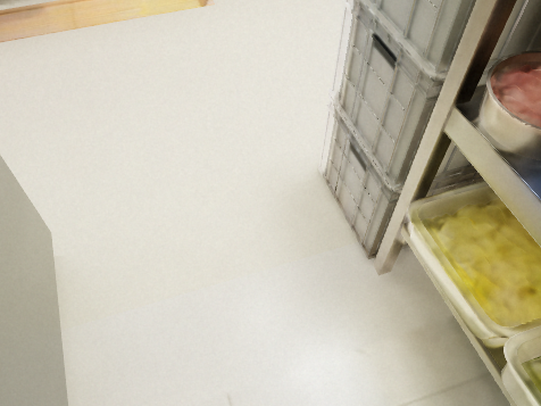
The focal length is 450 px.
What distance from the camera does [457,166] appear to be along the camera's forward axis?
103.3 cm

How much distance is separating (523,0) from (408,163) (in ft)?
1.108

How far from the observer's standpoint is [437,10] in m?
0.750

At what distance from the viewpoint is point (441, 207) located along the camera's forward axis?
96.9 centimetres

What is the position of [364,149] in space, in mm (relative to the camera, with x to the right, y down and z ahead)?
(226, -123, 1105)

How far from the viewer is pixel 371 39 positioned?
0.979 m

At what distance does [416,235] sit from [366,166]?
0.789ft

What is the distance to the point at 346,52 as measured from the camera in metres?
1.101

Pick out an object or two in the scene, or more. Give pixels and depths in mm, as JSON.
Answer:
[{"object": "gray plastic crate", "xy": [358, 187], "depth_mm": 1199}]

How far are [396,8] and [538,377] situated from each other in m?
0.708

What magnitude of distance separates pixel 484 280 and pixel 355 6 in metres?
0.628

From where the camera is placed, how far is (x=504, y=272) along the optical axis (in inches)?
35.20

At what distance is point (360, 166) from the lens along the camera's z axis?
1.159m

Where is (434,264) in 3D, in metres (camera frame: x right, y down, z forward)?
(0.329, 0.127, 0.902)

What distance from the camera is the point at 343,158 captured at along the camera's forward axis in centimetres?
125.1
